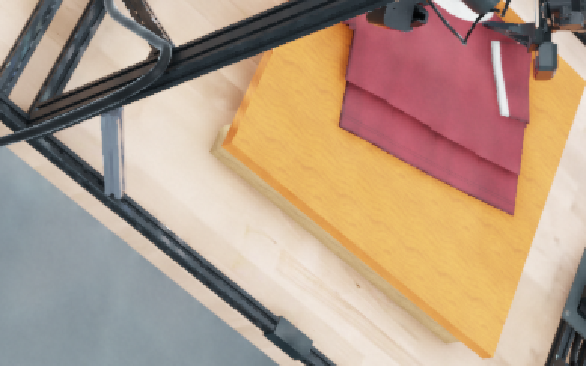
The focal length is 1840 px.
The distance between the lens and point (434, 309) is 2.38 m.
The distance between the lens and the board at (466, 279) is 2.43 m.
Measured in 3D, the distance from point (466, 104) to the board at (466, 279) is 0.24 m.
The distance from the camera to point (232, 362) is 3.20 m.
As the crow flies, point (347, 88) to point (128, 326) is 0.88 m.
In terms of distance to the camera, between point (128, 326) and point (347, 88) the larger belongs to point (128, 326).
